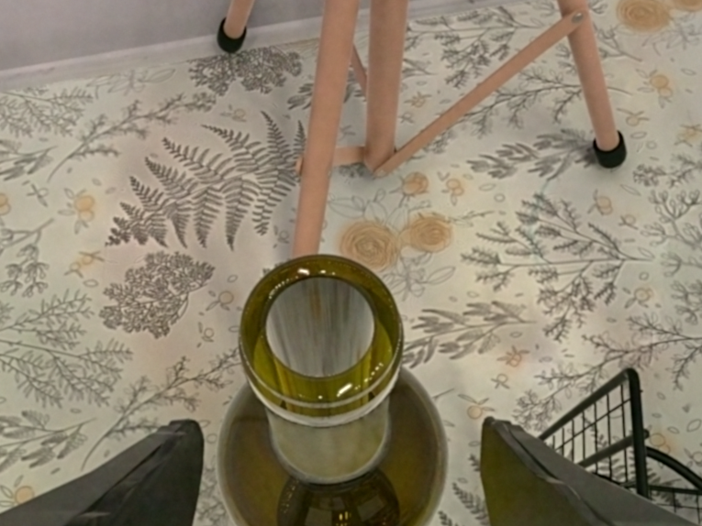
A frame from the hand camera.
If I'm looking through this camera, how far away is the point at (143, 170) (mm)?
=> About 479 millimetres.
I'd like to know how much farther the point at (521, 24) is than the olive green wine bottle near (339, 453) from where the camera is. Use mm.
=> About 397 millimetres.
Between the point at (618, 308) and the point at (14, 77), how much farther out is the latter (mm)?
=> About 95 millimetres.
Along the viewing direction, how far away is the point at (512, 199) (mm)?
=> About 470 millimetres.
Quick sanity check: the point at (305, 121) more than 310 millimetres out from the camera?
=> Yes.
